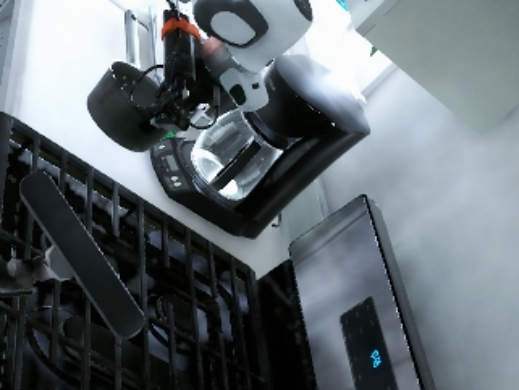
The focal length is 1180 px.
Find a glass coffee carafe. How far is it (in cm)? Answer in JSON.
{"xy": [240, 152], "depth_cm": 211.2}
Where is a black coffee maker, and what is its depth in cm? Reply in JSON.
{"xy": [306, 107], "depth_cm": 208.1}
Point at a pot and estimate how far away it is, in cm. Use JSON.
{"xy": [112, 99], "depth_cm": 188.4}
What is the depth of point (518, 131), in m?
2.027
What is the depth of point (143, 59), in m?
2.460
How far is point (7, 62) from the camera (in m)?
2.179
